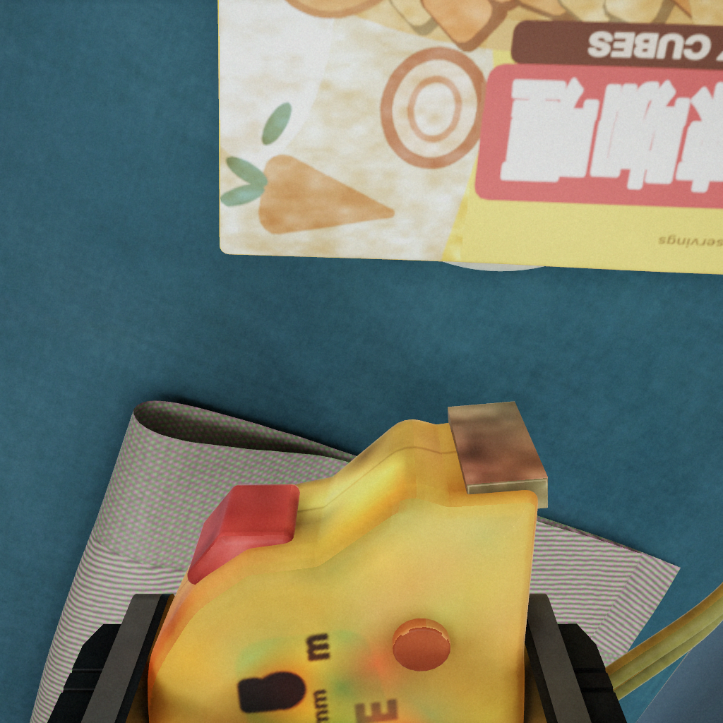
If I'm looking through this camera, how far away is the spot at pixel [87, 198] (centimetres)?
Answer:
24.6 cm
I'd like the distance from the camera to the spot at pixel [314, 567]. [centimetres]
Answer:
11.4 cm
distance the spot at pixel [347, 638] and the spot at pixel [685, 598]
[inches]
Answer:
9.7 in
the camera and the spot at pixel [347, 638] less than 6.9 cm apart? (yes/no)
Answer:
no
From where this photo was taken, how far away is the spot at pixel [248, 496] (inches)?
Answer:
5.1 in
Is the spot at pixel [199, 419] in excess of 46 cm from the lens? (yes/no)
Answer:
no
